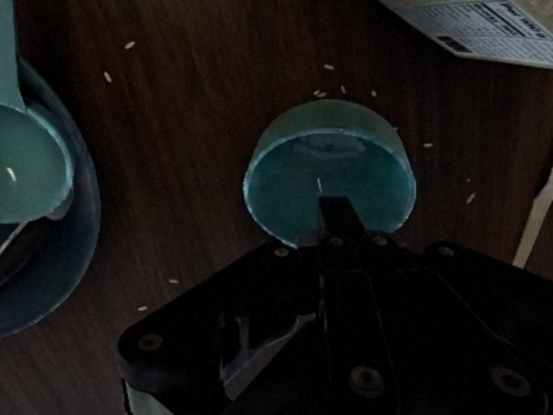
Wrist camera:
Distance between pixel x=16, y=73 and pixel x=39, y=70 please
1. 1.2 cm
2. 3.9 cm
3. 7.2 cm
4. 2.1 cm
-> 3
Guess how far pixel x=16, y=73 is from the lens.
1. 4.8 cm
2. 28.3 cm
3. 8.6 cm
4. 15.6 cm
-> 4
Find the depth of pixel x=398, y=23.
1. 24.6 cm
2. 14.3 cm
-> 1
What distance is pixel x=300, y=13 from the camera at?
1. 8.0 cm
2. 39.6 cm
3. 23.2 cm
4. 13.6 cm
-> 3
Tell me how far into the scene pixel x=39, y=70 sits, measured from the camera.
1. 12.5 cm
2. 38.0 cm
3. 21.8 cm
-> 3
Which is further into the scene, pixel x=446, y=257 or pixel x=324, y=188?
1. pixel x=446, y=257
2. pixel x=324, y=188
-> 2
